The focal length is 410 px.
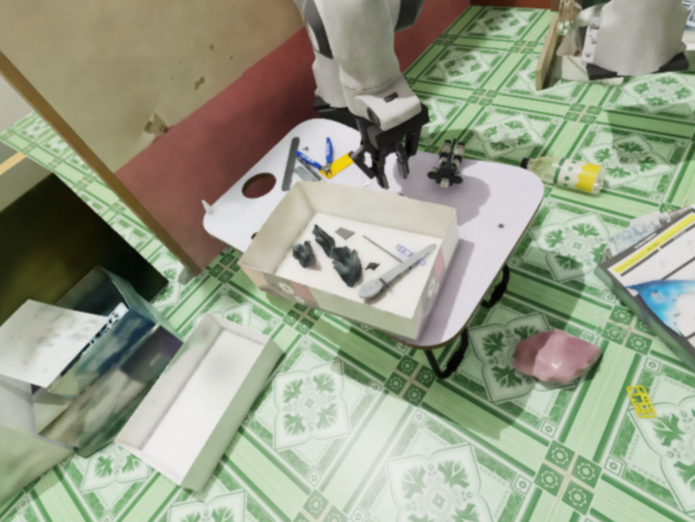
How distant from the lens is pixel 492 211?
70.7cm

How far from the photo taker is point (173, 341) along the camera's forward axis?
3.247ft

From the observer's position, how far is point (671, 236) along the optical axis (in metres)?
0.74

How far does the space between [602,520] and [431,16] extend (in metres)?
1.60

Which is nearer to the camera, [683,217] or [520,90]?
[683,217]

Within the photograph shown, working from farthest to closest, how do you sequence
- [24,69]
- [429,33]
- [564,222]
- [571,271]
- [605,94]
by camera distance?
[429,33] > [605,94] > [564,222] > [571,271] > [24,69]

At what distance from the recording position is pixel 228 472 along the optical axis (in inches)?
32.45

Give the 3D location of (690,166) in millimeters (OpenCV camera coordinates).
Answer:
(812, -223, 965)

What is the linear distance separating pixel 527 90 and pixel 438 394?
1010 mm

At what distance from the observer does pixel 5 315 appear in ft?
2.95

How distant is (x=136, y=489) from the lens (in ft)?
2.80

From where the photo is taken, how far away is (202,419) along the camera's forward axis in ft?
2.97

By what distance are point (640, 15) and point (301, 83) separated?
0.81 metres

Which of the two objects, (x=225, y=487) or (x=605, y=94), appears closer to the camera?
(x=225, y=487)

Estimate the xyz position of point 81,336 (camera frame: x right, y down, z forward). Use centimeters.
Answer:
(-56.3, 15.9, 88.9)

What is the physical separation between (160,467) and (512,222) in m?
0.82

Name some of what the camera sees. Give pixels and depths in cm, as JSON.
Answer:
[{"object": "empty white box lid", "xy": [211, 377], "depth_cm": 96.3}, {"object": "open blue box", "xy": [55, 363], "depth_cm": 85.2}, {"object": "pink plastic bag", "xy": [556, 355], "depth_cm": 74.4}]

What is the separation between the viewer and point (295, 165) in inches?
36.39
